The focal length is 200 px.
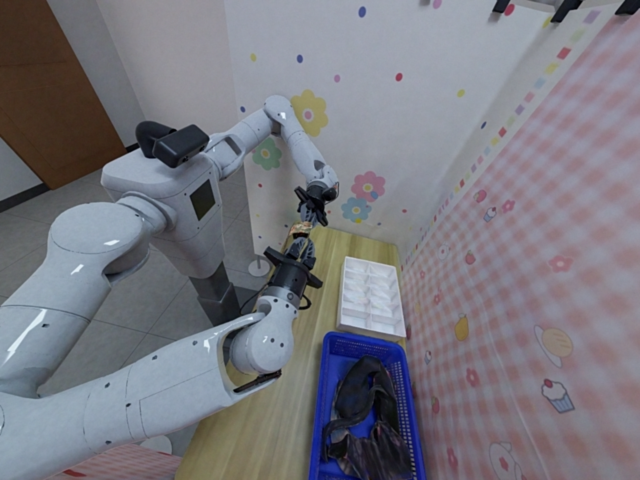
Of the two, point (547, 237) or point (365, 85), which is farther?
point (365, 85)

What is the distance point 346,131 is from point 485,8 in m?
0.465

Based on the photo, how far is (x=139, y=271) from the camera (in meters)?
1.570

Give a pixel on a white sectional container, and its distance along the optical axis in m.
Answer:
[379,306], 0.841 m

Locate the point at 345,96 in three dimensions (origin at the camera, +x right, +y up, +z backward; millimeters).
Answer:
(92, 522, -726)

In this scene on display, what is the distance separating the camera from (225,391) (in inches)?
10.51

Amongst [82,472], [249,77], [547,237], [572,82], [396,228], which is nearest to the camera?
[547,237]

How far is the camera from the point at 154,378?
246 mm

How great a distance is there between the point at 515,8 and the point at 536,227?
58.7 centimetres

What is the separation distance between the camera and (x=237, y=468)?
0.495 m

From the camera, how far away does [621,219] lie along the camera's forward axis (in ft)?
0.947

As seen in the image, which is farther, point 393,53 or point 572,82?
point 393,53

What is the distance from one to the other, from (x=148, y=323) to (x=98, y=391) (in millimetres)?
1460

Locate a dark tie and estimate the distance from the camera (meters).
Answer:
(332, 424), 0.541 meters

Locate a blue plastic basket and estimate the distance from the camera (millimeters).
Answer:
(332, 367), 674 millimeters

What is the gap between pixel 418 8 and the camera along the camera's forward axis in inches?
21.68

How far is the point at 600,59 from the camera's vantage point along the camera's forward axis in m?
0.366

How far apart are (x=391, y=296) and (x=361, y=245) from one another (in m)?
0.325

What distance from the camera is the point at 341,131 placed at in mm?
808

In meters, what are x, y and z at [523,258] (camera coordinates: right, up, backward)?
(0.422, -0.039, -0.414)
